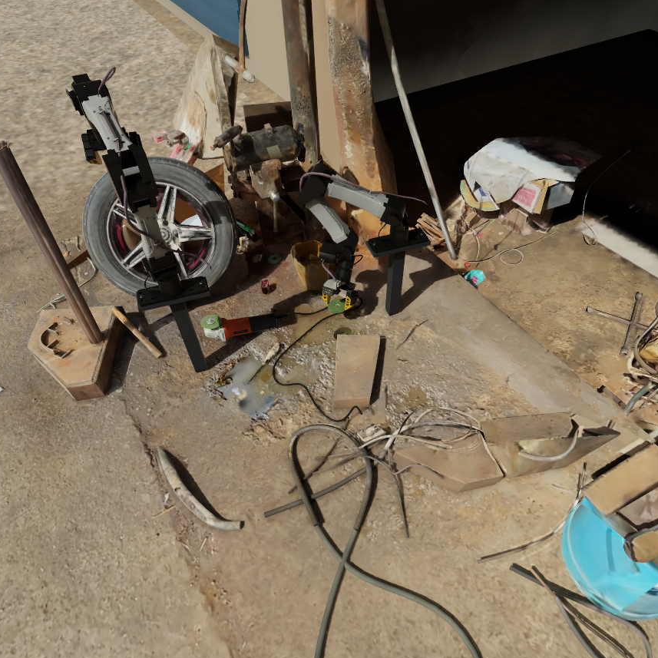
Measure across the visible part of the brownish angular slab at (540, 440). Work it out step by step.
Physical size ≈ 35.4 cm
Edge pixels: (490, 450), (608, 427)
Size in the image = √((608 - 490)² + (450 - 427)²) = 120 px
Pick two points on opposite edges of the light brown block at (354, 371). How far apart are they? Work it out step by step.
Physical size ≈ 13.5 cm
Edge pixels: (335, 371), (374, 373)
Size in the image = √((374 - 335)² + (373 - 371)²) = 39 px
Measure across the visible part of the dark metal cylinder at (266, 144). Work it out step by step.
Physical size ≈ 27.9 cm
Edge pixels: (223, 158), (303, 133)
Size in the image = √((303 - 223)² + (158 - 133)²) = 84 px
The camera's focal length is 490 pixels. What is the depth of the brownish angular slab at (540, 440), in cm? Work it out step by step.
Depth = focal length · physical size / size in the image = 490 · 35.4 / 120 = 144.6 cm
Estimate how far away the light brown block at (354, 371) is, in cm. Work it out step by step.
Depth = focal length · physical size / size in the image = 490 · 13.5 / 39 = 169.6 cm
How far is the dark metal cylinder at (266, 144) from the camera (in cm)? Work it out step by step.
Depth = focal length · physical size / size in the image = 490 · 27.9 / 84 = 162.8 cm
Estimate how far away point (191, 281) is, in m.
1.51
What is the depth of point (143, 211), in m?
1.22
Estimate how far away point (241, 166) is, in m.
1.57
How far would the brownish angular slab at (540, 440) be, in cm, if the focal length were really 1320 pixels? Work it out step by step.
Depth = focal length · physical size / size in the image = 1320 · 35.4 / 120 = 389.4 cm
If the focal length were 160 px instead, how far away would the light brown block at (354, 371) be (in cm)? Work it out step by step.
Depth = focal length · physical size / size in the image = 160 · 13.5 / 39 = 55.4 cm
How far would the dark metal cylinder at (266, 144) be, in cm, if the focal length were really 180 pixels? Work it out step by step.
Depth = focal length · physical size / size in the image = 180 · 27.9 / 84 = 59.8 cm
